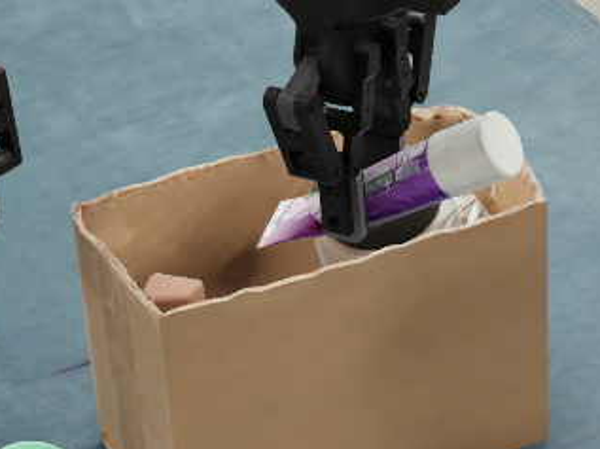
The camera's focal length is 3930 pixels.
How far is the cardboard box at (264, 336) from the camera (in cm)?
217.2
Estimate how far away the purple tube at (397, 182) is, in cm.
189.9
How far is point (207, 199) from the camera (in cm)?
216.9
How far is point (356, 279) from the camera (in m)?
2.070
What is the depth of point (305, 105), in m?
1.842
